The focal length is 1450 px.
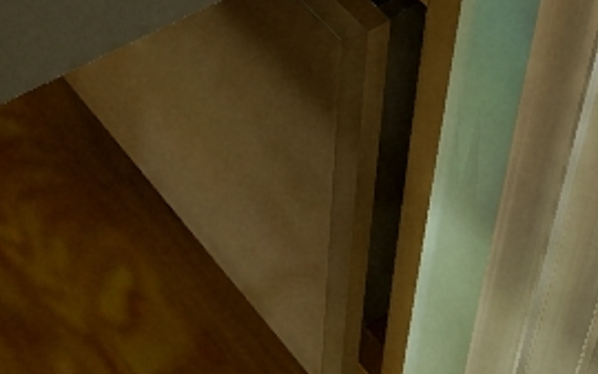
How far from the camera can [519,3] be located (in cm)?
55.2

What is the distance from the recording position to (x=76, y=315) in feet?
3.514

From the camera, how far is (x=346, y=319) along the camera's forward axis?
806 millimetres

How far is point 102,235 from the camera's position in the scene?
3.664 ft

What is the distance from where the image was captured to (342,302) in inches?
31.23

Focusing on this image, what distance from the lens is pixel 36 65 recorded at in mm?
553

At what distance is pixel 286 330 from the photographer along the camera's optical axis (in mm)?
874

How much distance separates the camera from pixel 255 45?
720 millimetres

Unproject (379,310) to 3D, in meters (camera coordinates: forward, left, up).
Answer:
(0.888, -0.050, -0.076)

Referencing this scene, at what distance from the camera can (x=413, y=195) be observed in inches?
28.69

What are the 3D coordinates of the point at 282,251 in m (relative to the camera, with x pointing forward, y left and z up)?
(0.820, 0.009, -0.036)
